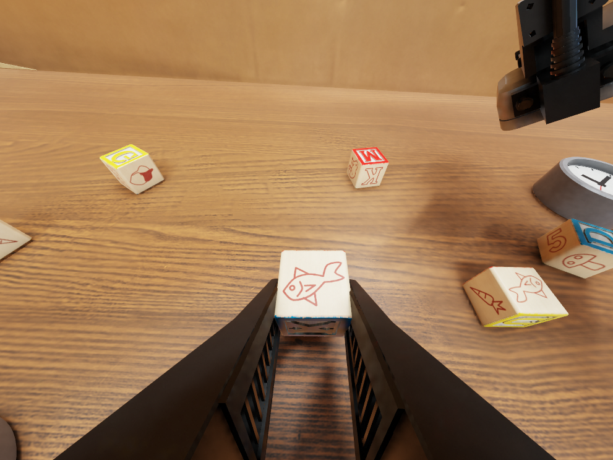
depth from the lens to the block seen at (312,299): 7.7 centimetres
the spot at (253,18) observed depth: 34.1 centimetres
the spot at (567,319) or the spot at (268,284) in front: the spot at (268,284)
